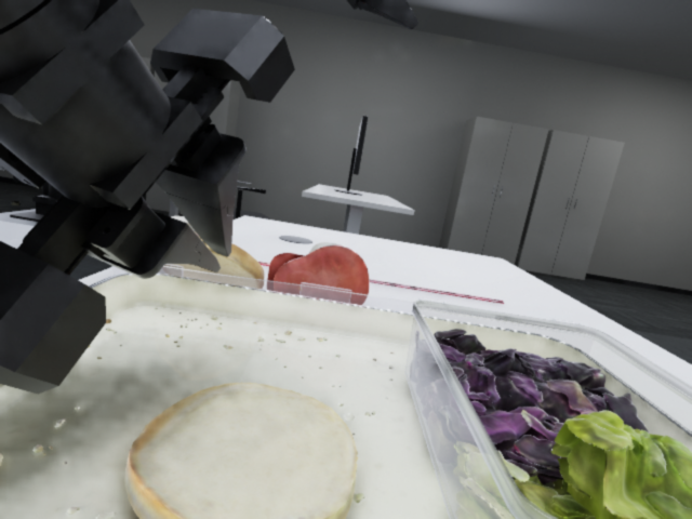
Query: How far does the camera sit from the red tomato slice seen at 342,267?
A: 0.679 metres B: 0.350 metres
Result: B
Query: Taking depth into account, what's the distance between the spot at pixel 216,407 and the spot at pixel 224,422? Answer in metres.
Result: 0.012 metres
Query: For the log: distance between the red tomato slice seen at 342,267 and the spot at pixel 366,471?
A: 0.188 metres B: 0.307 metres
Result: A
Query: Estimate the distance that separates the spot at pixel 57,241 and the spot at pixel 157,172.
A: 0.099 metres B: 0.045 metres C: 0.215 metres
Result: B
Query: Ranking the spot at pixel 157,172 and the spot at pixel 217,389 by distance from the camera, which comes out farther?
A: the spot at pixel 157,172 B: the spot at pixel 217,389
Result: B
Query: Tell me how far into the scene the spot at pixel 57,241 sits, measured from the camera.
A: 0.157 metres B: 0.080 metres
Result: A
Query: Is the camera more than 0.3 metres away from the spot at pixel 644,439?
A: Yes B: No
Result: B
